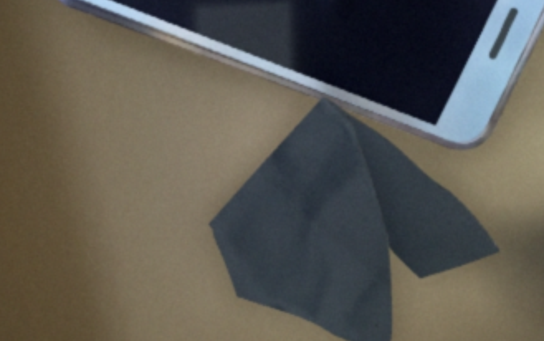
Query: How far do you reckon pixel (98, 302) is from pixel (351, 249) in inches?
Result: 4.3 inches
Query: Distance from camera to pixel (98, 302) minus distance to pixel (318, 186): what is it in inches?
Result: 1.2 inches
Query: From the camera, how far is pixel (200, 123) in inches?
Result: 7.4 inches
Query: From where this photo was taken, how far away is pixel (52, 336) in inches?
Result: 8.3 inches
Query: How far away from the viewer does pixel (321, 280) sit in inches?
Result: 7.4 inches
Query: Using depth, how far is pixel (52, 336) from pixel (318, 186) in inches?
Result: 5.3 inches
